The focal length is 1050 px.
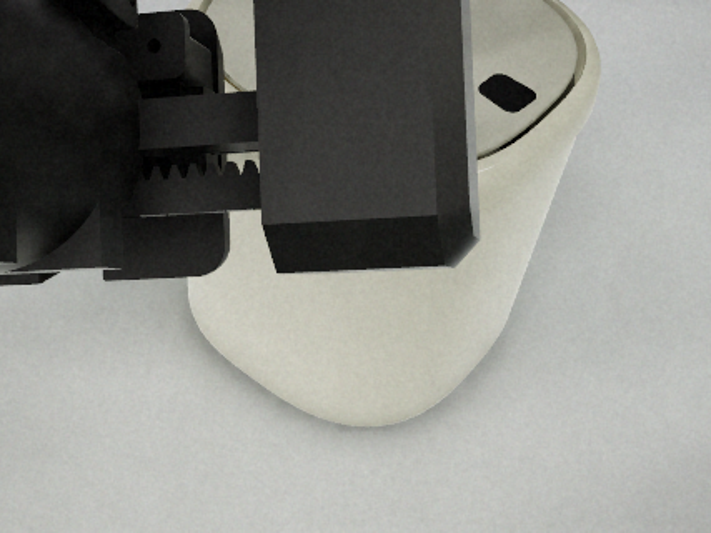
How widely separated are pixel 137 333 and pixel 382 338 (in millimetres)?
115

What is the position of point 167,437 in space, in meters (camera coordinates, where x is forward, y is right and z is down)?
(0.391, -0.070, 0.063)

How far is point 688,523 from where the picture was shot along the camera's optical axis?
1.279ft

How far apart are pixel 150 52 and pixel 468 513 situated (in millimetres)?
228

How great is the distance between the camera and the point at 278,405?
40.6cm

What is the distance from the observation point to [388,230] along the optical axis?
0.20 m

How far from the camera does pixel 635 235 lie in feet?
1.61

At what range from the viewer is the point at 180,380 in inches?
16.09

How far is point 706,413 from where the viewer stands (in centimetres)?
42.5

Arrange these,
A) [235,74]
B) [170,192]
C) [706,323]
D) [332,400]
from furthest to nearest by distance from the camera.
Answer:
[706,323], [332,400], [235,74], [170,192]

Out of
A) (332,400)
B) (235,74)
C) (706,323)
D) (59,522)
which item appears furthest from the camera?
(706,323)

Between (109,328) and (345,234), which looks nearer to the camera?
(345,234)

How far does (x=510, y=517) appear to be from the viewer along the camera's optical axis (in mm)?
384

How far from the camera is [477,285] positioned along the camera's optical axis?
35.8cm

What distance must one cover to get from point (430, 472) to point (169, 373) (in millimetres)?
108

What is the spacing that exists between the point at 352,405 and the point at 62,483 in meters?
0.11

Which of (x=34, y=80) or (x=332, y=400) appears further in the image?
(x=332, y=400)

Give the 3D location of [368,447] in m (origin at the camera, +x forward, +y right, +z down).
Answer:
(0.397, 0.005, 0.068)

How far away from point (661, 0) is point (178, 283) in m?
0.36

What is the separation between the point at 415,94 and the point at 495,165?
0.399 ft

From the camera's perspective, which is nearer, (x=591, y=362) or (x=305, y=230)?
(x=305, y=230)

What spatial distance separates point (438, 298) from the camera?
34.8 centimetres

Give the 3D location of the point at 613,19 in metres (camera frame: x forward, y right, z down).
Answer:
(0.610, 0.150, -0.144)
